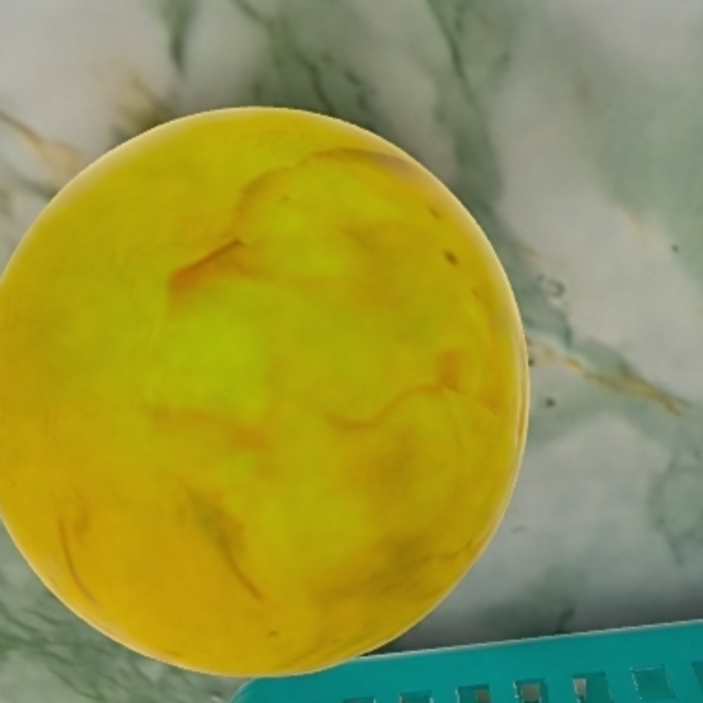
If I'm looking through this camera, how far away is the round yellow fruit at (320, 331)? Tell me briefly. -> Its depth is about 0.131 metres.
Need depth of point (322, 385) from the camera. Tell me briefly. -> Close to 0.130 metres.
what's the real distance point (62, 437) to the round yellow fruit at (320, 331)
Tell me briefly. -> I'd say 0.030 metres.
Let me know the depth of point (41, 473). Tell me briefly. -> It's about 0.136 metres away.
Range to point (62, 437)? Tell me briefly. -> 0.133 metres or so.
What's the depth of point (238, 276) in this frame? Tell me briefly. -> 0.131 metres, roughly.
Camera-to-point (235, 145) range? Tell me briefly. -> About 0.141 metres from the camera.
